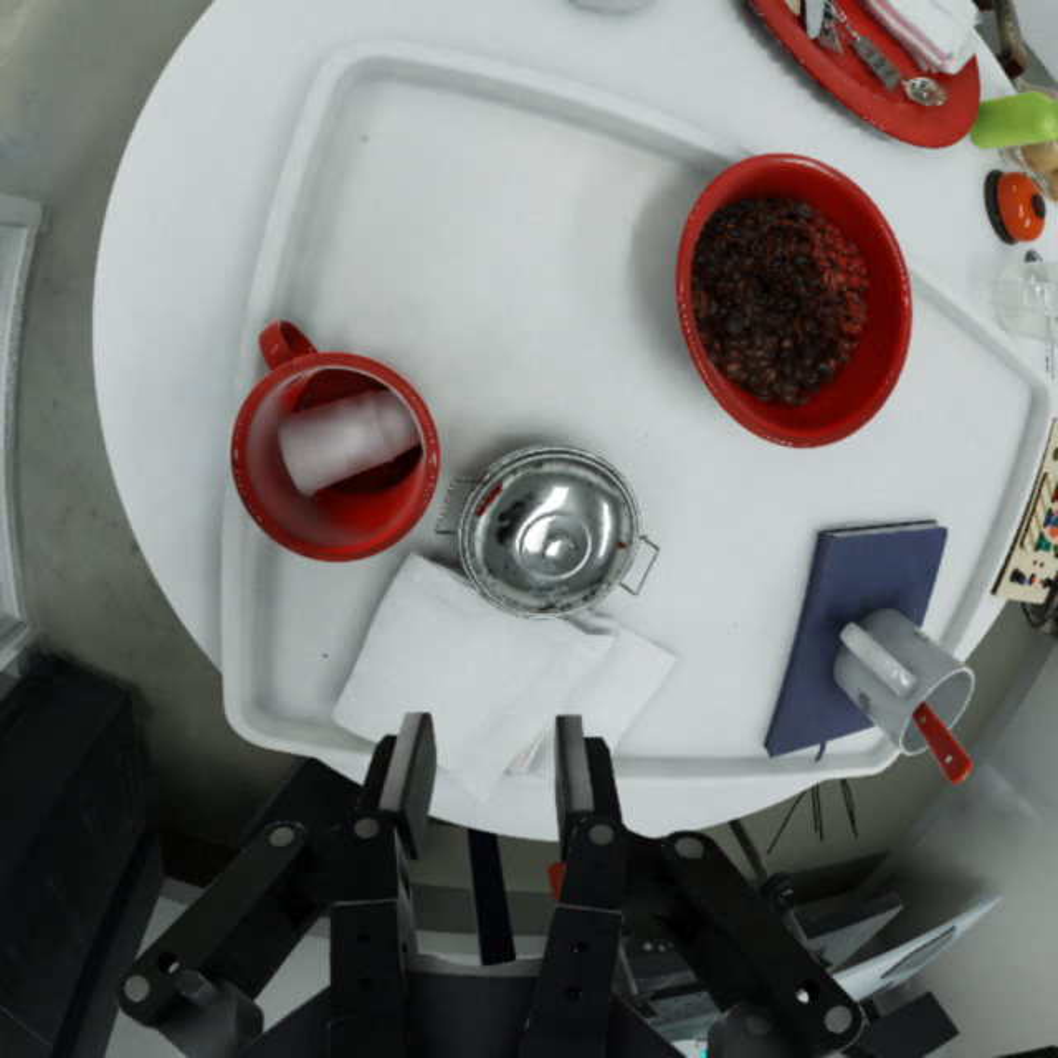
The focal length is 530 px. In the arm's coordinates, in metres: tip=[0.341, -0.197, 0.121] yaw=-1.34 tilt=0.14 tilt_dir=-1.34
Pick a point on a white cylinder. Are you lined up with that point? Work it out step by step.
White cylinder: at (324, 452)
Going straight down, the gripper lands at: (471, 542)
Gap right in the image ≈ -0.071 m
Gap up in the image ≈ 0.053 m
Image right, in the arm's axes = (cos(yaw), sin(yaw)) = (cos(-1.34), sin(-1.34)) = (0.229, -0.973)
Image up, in the arm's axes = (-sin(yaw), cos(yaw)) = (0.973, 0.229)
Move = gap right · image right + gap up · image up = -0.071 · (0.229, -0.973) + 0.053 · (0.973, 0.229) = (0.035, 0.081) m
Target = tip + move = (0.341, -0.197) + (0.035, 0.081) = (0.376, -0.116) m
Distance to move = √(0.035² + 0.081²) = 0.088 m
Lined up (within 0.02 m)? 0.088 ≥ 0.02, so no
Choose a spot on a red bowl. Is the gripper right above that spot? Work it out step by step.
Red bowl: at (888, 306)
Going straight down, the gripper lands at: (471, 542)
Gap right in the image ≈ 0.249 m
Gap up in the image ≈ 0.140 m
Image right, in the arm's axes = (cos(yaw), sin(yaw)) = (cos(-1.34), sin(-1.34)) = (0.229, -0.973)
Image up, in the arm's axes = (-sin(yaw), cos(yaw)) = (0.973, 0.229)
Move = gap right · image right + gap up · image up = 0.249 · (0.229, -0.973) + 0.140 · (0.973, 0.229) = (0.193, -0.210) m
Target = tip + move = (0.341, -0.197) + (0.193, -0.210) = (0.534, -0.407) m
Distance to move = √(0.193² + (-0.210)²) = 0.285 m
Lined up (within 0.02 m)? 0.285 ≥ 0.02, so no
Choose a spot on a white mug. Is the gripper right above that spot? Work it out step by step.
White mug: at (888, 665)
Going straight down, the gripper lands at: (471, 542)
Gap right in the image ≈ 0.268 m
Gap up in the image ≈ -0.088 m
Image right, in the arm's axes = (cos(yaw), sin(yaw)) = (cos(-1.34), sin(-1.34)) = (0.229, -0.973)
Image up, in the arm's axes = (-sin(yaw), cos(yaw)) = (0.973, 0.229)
Move = gap right · image right + gap up · image up = 0.268 · (0.229, -0.973) + (-0.088) · (0.973, 0.229) = (-0.024, -0.281) m
Target = tip + move = (0.341, -0.197) + (-0.024, -0.281) = (0.317, -0.478) m
Distance to move = √((-0.024)² + (-0.281)²) = 0.282 m
Lined up (within 0.02 m)? 0.282 ≥ 0.02, so no
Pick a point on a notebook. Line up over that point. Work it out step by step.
Notebook: at (840, 592)
Going straight down, the gripper lands at: (471, 542)
Gap right in the image ≈ 0.272 m
Gap up in the image ≈ -0.068 m
Image right, in the arm's axes = (cos(yaw), sin(yaw)) = (cos(-1.34), sin(-1.34)) = (0.229, -0.973)
Image up, in the arm's axes = (-sin(yaw), cos(yaw)) = (0.973, 0.229)
Move = gap right · image right + gap up · image up = 0.272 · (0.229, -0.973) + (-0.068) · (0.973, 0.229) = (-0.004, -0.280) m
Target = tip + move = (0.341, -0.197) + (-0.004, -0.280) = (0.337, -0.477) m
Distance to move = √((-0.004)² + (-0.280)²) = 0.280 m
Lined up already (within 0.02 m)? 0.280 ≥ 0.02, so no
